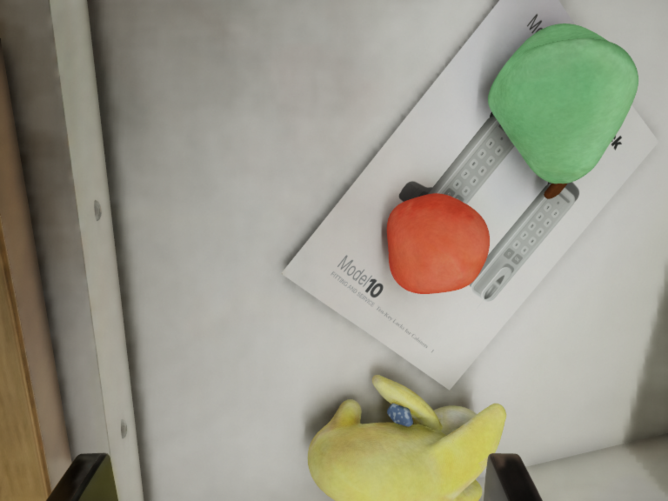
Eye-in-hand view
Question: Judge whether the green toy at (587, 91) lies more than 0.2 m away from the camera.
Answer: yes

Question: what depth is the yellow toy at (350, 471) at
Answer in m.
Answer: approximately 0.285 m

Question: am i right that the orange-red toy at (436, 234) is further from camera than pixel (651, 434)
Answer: no

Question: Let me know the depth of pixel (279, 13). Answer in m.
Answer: approximately 0.247 m

